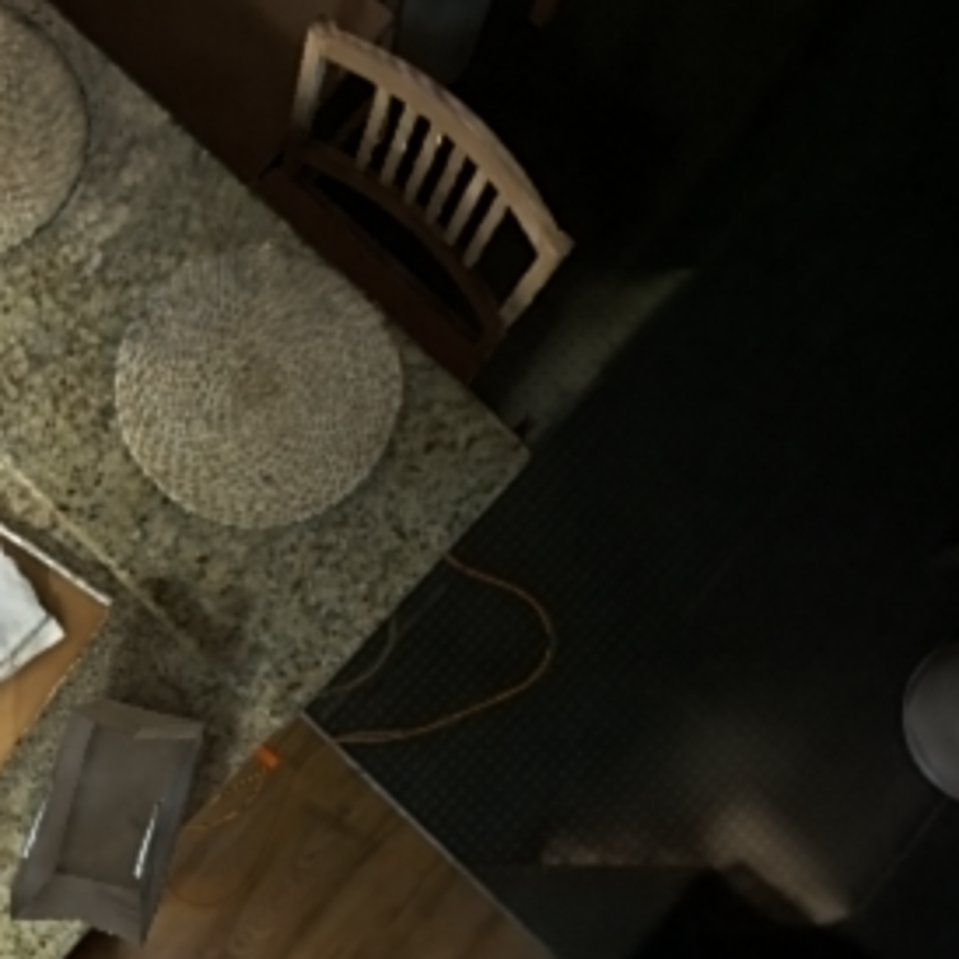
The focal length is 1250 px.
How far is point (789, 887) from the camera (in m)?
2.58
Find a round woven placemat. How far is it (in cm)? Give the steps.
Pixel: (229, 341)
Edge pixels: (116, 388), (398, 388)
Size in pixels = 398 - 116 = 282 px
True size ≈ 37.5 cm
Depth = focal length · true size / size in pixels = 1250 · 37.5 / 282 = 166.2 cm
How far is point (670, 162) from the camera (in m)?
2.85
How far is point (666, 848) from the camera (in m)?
2.57
